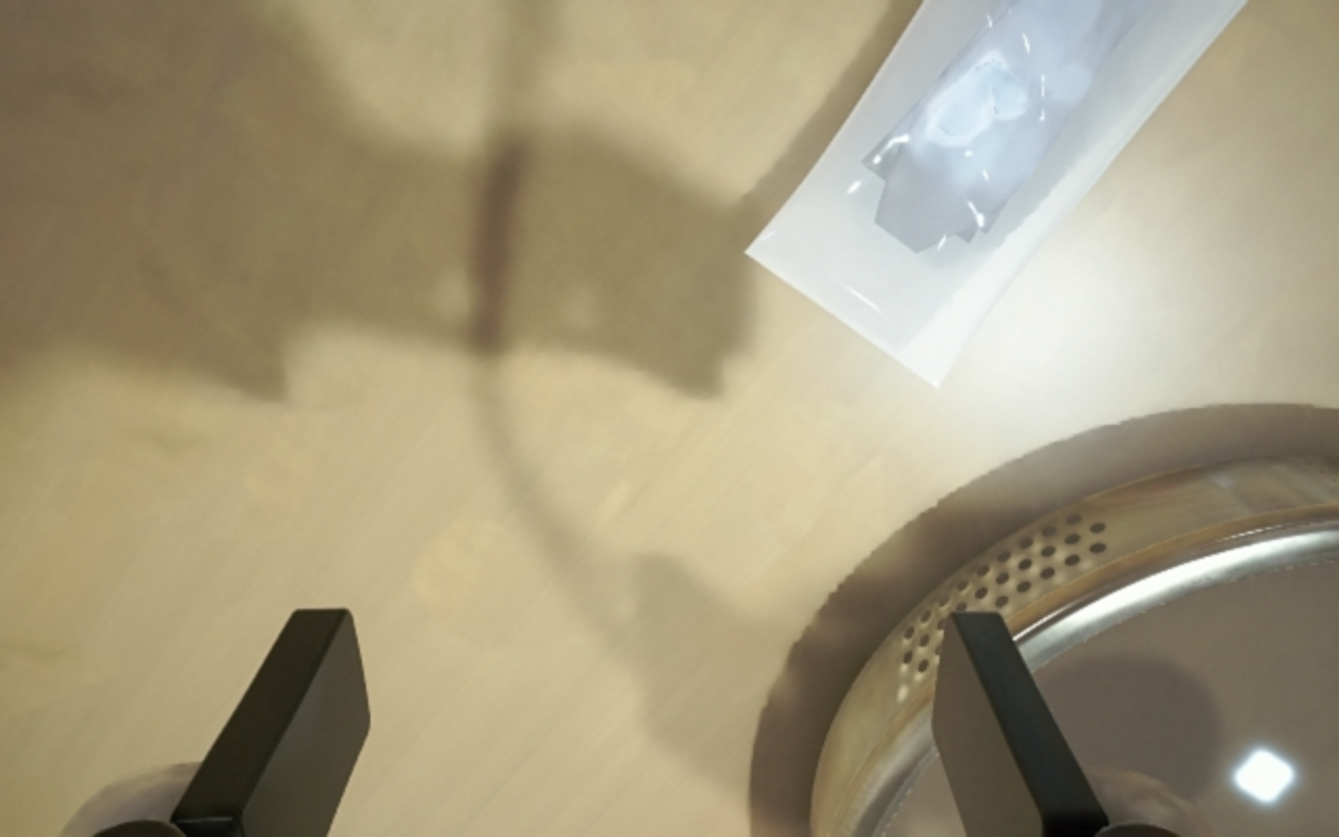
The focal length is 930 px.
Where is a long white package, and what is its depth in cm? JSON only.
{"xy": [921, 170], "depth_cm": 16.0}
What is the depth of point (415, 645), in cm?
22.1
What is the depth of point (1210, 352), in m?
0.193
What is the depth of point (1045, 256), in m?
0.185
